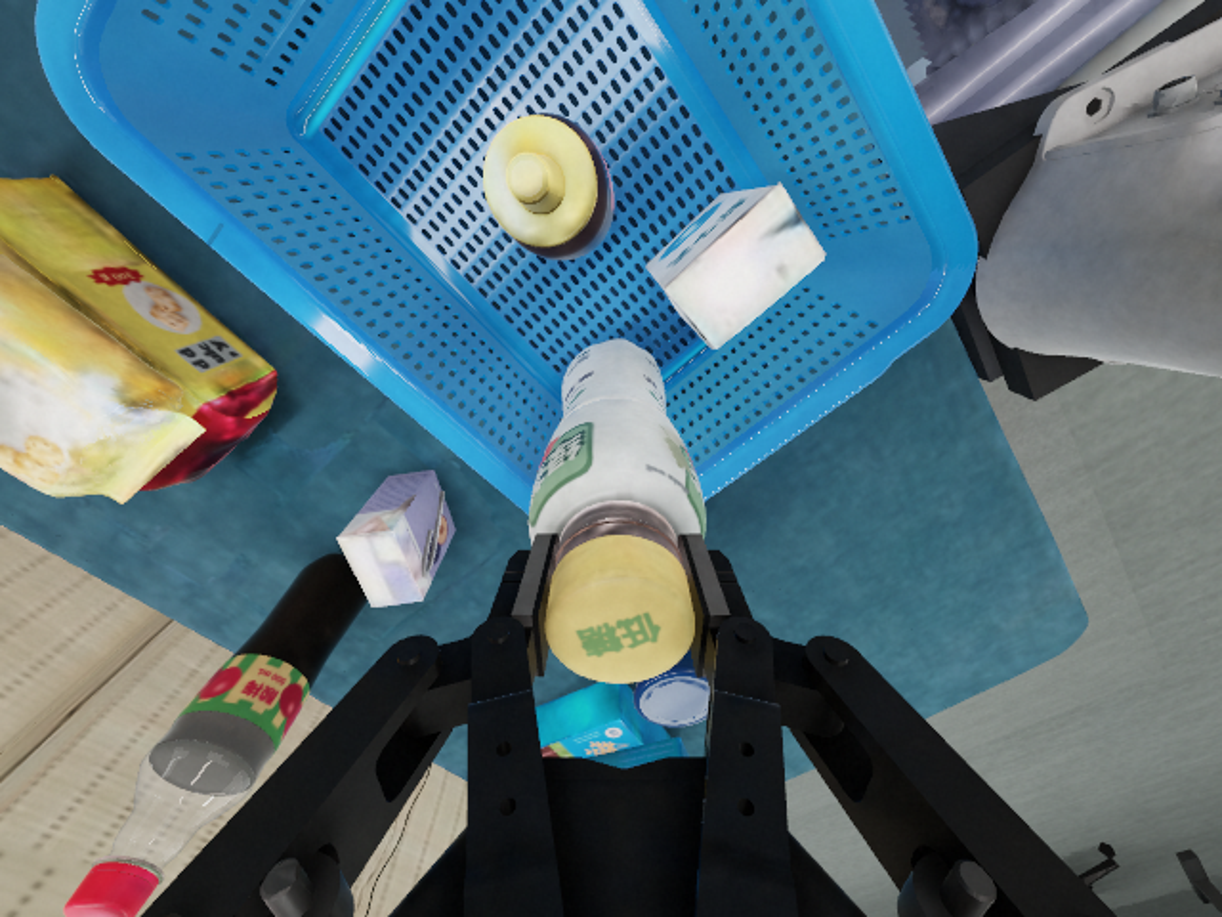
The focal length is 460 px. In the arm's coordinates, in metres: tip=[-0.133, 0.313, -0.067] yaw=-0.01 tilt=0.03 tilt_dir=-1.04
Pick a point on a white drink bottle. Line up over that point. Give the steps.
White drink bottle: at (611, 474)
Spot straight below the gripper: (617, 550)
Gap right in the image ≈ -0.001 m
Gap up in the image ≈ 0.027 m
Image right, in the arm's axes = (cos(yaw), sin(yaw)) = (cos(-0.01), sin(-0.01)) = (1.000, -0.010)
Image up, in the arm's axes = (-sin(yaw), cos(yaw)) = (0.010, 1.000)
Move = gap right · image right + gap up · image up = -0.001 · (1.000, -0.010) + 0.027 · (0.010, 1.000) = (-0.001, 0.027) m
New position = tip + move = (-0.133, 0.313) + (-0.001, 0.027) = (-0.134, 0.340) m
Distance to move = √((-0.001)² + 0.027²) = 0.027 m
Already lined up (within 0.02 m)? 0.027 ≥ 0.02, so no
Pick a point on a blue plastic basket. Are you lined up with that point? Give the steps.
Blue plastic basket: at (900, 285)
Spot straight below the gripper: (617, 550)
Gap right in the image ≈ 0.153 m
Gap up in the image ≈ 0.067 m
Image right, in the arm's axes = (cos(yaw), sin(yaw)) = (cos(-0.01), sin(-0.01)) = (1.000, -0.010)
Image up, in the arm's axes = (-sin(yaw), cos(yaw)) = (0.010, 1.000)
Move = gap right · image right + gap up · image up = 0.153 · (1.000, -0.010) + 0.067 · (0.010, 1.000) = (0.154, 0.065) m
New position = tip + move = (-0.133, 0.313) + (0.154, 0.065) = (0.021, 0.378) m
Distance to move = √(0.154² + 0.065²) = 0.167 m
Lined up (within 0.02 m)? 0.167 ≥ 0.02, so no
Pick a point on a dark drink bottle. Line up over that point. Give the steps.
Dark drink bottle: at (270, 702)
Spot straight below the gripper: (617, 550)
Gap right in the image ≈ -0.224 m
Gap up in the image ≈ -0.181 m
Image right, in the arm's axes = (cos(yaw), sin(yaw)) = (cos(-0.01), sin(-0.01)) = (1.000, -0.010)
Image up, in the arm's axes = (-sin(yaw), cos(yaw)) = (0.010, 1.000)
Move = gap right · image right + gap up · image up = -0.224 · (1.000, -0.010) + (-0.181) · (0.010, 1.000) = (-0.226, -0.179) m
New position = tip + move = (-0.133, 0.313) + (-0.226, -0.179) = (-0.359, 0.134) m
Distance to move = √((-0.226)² + (-0.179)²) = 0.288 m
Already lined up (within 0.02 m)? 0.288 ≥ 0.02, so no
